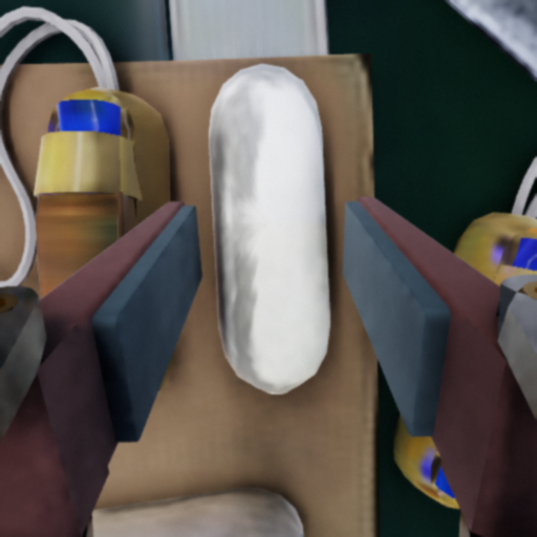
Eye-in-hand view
the spot at (x=206, y=169) distance (gripper tips): 4.5 centimetres
Image vertical correction to aim the gripper at the spot at (x=209, y=19): Up
wrist-cam gripper alignment to the spot at (x=339, y=109): Right 2.2 centimetres, then up 3.0 centimetres
